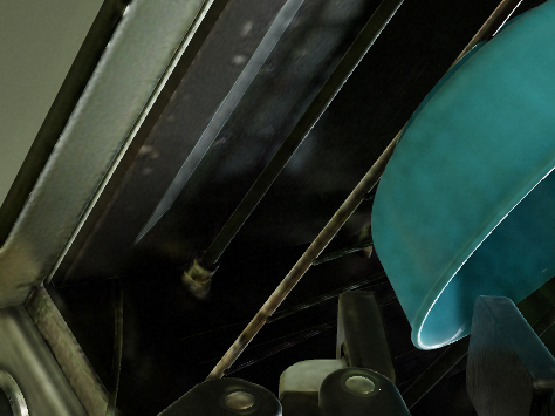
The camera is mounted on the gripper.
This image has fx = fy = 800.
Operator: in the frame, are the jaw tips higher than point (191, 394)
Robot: yes
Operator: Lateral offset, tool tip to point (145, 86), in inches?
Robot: left 2.8
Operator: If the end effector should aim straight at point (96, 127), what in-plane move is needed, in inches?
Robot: left 3.4, up 1.0
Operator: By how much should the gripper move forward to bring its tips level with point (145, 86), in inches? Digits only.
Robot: 4.1
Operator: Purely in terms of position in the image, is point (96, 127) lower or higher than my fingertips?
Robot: higher
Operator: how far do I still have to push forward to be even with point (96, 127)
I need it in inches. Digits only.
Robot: 4.0
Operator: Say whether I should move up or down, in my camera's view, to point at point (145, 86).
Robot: up
